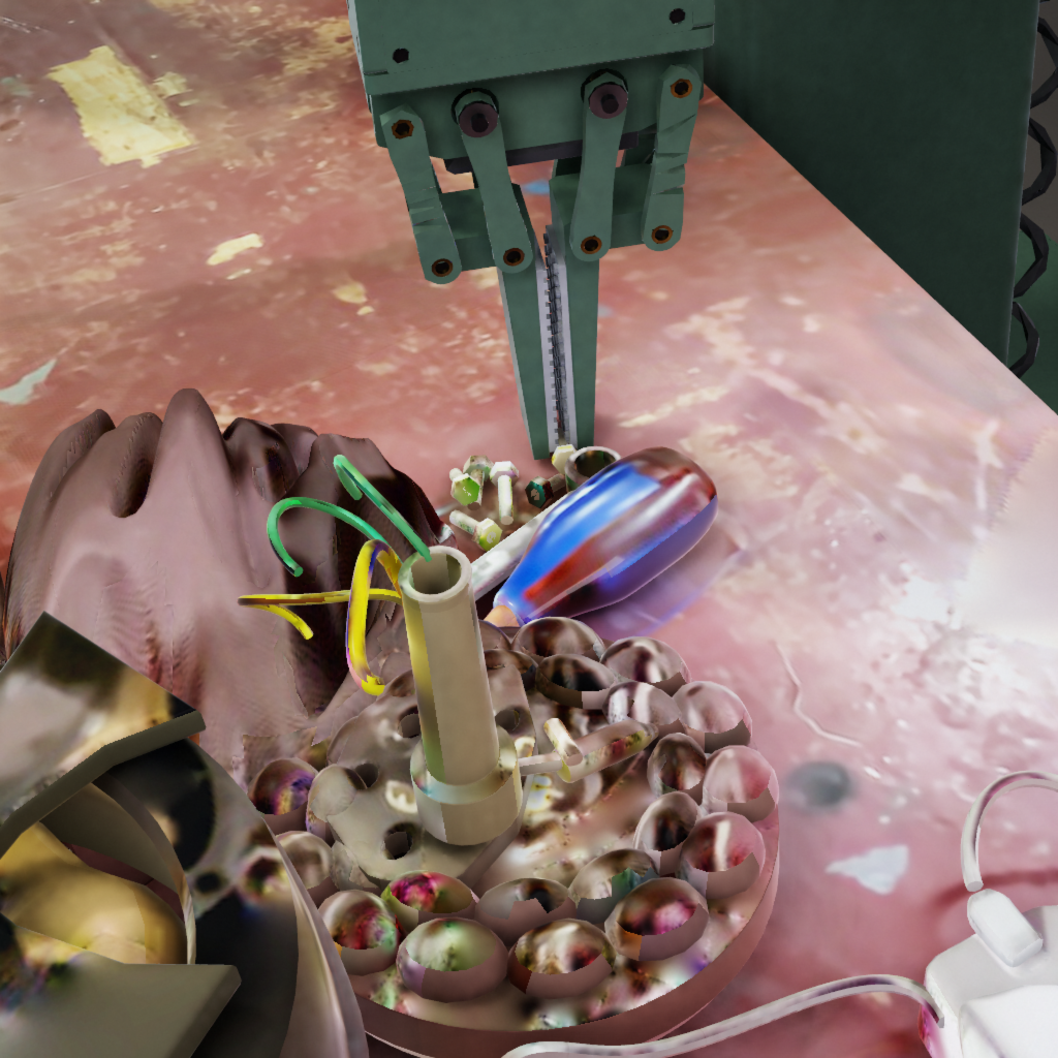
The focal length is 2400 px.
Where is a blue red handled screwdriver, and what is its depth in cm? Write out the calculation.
Location: (607, 511)
Edges: (562, 501), (631, 594)
Size in pixels = √((631 − 562)² + (594 − 501)²) = 116 px
Physical size ≈ 3.4 cm
Depth = focal length × physical size / size in pixels = 2400 × 3.4 / 116 = 70.3 cm
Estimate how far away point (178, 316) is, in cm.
78.6
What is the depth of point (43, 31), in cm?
93.4
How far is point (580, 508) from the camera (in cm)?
66.7
